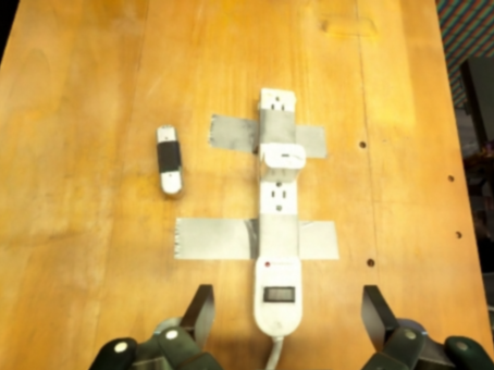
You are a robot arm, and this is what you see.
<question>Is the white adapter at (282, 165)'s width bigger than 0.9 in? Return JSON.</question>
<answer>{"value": true}</answer>
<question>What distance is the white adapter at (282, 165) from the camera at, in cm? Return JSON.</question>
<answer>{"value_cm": 29.7}</answer>
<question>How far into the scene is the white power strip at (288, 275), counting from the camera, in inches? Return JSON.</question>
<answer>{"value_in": 12.2}</answer>
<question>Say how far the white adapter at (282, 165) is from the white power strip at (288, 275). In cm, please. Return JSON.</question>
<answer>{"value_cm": 11.4}</answer>
